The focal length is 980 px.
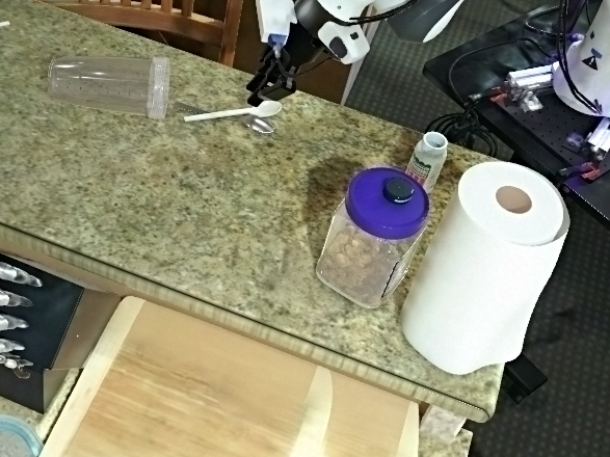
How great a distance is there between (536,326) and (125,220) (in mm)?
1585

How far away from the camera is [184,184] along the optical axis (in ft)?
5.064

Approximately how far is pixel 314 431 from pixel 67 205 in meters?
0.499

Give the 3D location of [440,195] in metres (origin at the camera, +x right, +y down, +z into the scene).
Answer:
(0.219, -0.054, 1.630)

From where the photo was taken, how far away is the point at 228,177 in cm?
157.0

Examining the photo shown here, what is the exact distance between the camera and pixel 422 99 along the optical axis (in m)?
3.265

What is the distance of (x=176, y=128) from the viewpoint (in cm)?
161.8

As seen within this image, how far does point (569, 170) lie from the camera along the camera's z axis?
6.564 feet

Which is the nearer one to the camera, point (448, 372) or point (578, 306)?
point (448, 372)

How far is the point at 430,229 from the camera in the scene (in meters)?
1.580

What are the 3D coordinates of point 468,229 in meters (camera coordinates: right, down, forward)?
(0.199, 0.001, 1.230)

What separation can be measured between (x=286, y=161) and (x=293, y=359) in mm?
335

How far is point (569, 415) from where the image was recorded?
8.485 ft

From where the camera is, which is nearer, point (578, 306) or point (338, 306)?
point (338, 306)

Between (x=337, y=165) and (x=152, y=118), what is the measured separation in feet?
1.038

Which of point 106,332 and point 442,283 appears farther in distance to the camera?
point 106,332

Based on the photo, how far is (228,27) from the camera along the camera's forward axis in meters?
2.151
